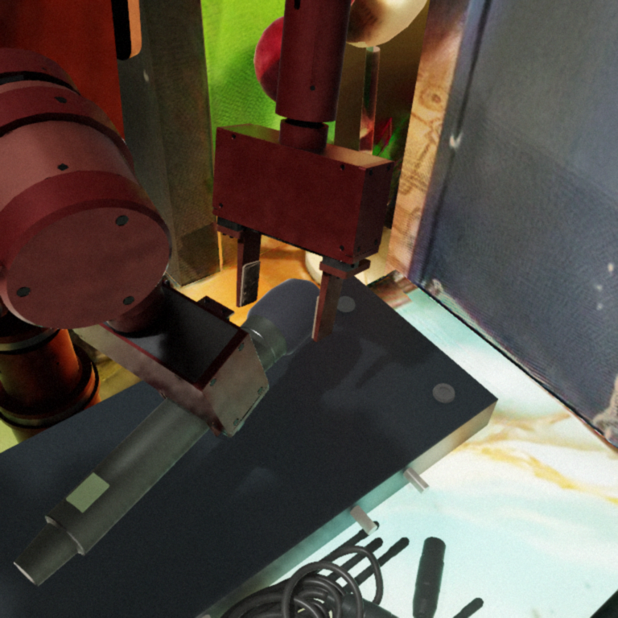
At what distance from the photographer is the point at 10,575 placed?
50.2cm

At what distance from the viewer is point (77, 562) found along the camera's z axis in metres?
0.51

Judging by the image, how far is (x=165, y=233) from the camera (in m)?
0.23

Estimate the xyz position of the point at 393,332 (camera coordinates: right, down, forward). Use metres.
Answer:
(0.089, 0.025, 0.696)

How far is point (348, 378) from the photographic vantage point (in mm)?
650

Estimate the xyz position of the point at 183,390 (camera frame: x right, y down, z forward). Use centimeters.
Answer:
(-7.3, 4.8, 38.6)

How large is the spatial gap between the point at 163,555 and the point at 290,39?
40.1 centimetres

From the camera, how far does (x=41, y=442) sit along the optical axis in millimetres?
585

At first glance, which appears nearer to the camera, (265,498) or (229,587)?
(229,587)

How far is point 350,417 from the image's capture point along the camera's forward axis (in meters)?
0.62

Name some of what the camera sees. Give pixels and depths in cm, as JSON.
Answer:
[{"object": "wireless microphone", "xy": [117, 497], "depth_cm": 44.5}, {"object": "coiled cables", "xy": [336, 601], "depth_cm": 51.7}]

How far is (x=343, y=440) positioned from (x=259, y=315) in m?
0.14

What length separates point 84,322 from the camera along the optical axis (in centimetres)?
24.1

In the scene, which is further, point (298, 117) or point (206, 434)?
point (206, 434)

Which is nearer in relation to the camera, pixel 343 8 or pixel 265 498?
pixel 343 8

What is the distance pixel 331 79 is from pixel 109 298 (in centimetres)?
29.7

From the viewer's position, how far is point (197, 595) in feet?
1.63

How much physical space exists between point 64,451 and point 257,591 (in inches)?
8.20
